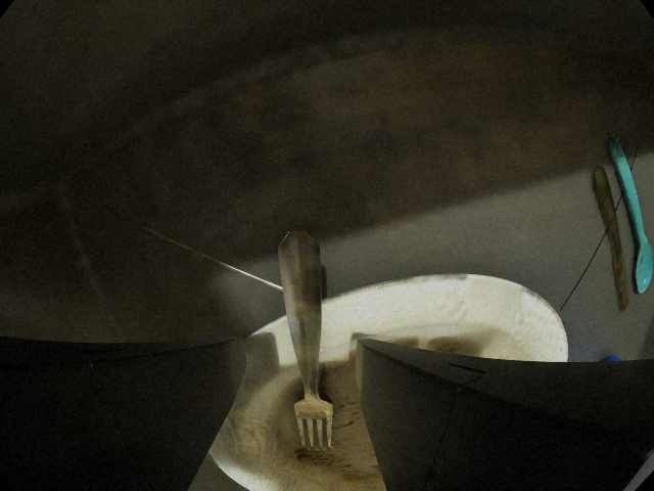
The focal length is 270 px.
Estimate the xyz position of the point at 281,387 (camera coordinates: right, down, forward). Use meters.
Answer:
(-0.027, 0.083, 0.144)

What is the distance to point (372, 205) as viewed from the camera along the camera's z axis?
13.1 centimetres

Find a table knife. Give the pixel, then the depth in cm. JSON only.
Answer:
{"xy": [610, 218], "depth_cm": 12.4}

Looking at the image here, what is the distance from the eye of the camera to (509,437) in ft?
0.05

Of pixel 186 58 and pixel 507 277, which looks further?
pixel 507 277

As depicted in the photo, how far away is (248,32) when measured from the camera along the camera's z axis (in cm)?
7.7

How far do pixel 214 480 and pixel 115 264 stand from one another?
219 mm

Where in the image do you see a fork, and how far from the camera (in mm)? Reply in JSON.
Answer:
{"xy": [292, 265], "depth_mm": 97}

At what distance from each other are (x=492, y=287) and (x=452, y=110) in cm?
8.8

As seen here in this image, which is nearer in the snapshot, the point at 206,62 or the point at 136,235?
the point at 206,62

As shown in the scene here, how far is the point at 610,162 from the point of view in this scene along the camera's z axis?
0.387 ft

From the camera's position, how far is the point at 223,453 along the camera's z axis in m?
0.15

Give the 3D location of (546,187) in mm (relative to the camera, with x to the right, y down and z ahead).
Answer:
(133, -35, 126)

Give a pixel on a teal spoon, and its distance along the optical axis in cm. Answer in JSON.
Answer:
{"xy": [615, 145], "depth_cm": 10.9}

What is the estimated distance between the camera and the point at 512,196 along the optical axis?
0.422ft

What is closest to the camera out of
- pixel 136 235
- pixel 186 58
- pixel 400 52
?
pixel 186 58

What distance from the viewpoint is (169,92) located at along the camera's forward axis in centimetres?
10.0

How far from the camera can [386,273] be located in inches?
5.55

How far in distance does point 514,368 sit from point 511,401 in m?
0.01

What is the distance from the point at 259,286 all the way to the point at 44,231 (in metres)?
0.15
